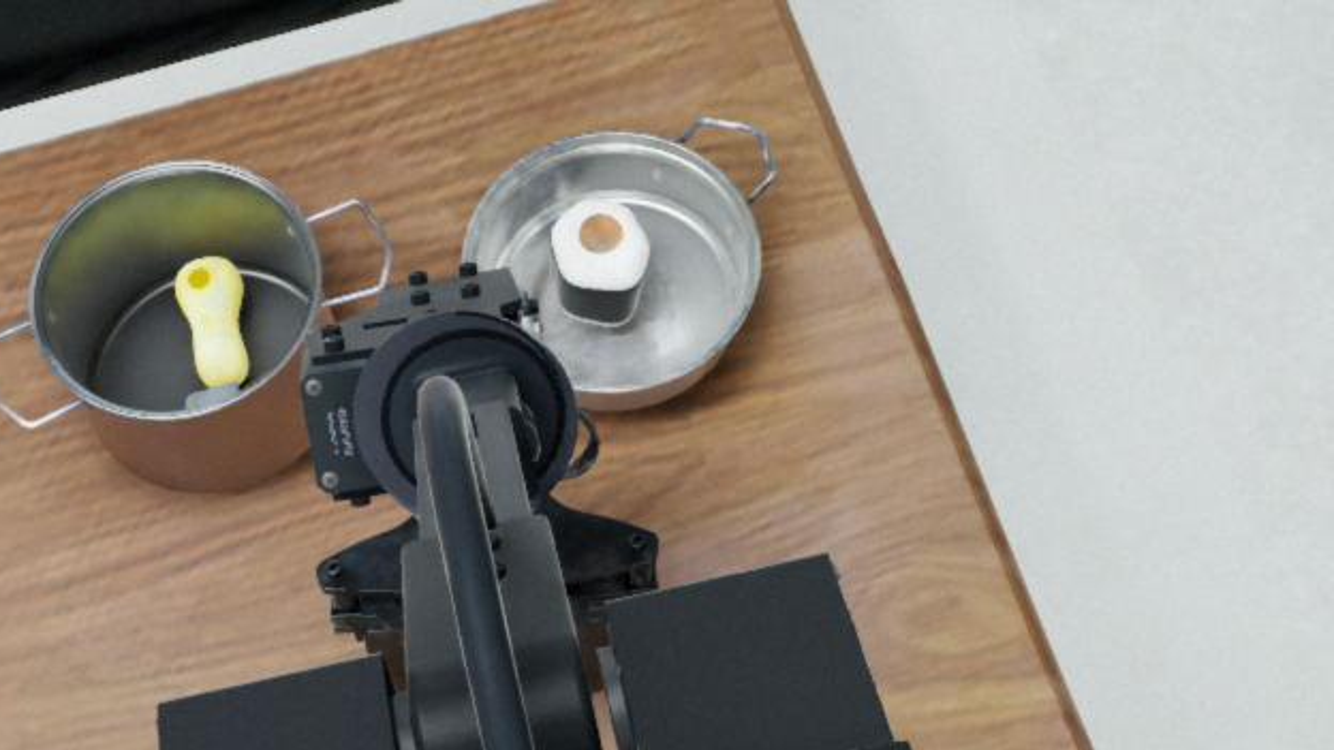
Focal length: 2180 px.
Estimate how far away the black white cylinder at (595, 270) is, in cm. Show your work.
Actual span ≈ 4.3 cm
Opposite edges: (585, 322), (609, 201)
Span in pixels = sqrt((609 - 585)^2 + (322 - 201)^2) = 123 px
Depth = focal length * actual span / span in pixels = 2180 * 4.3 / 123 = 76.2 cm
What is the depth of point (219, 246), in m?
0.77
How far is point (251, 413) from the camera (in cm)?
70.4
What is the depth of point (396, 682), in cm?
68.1
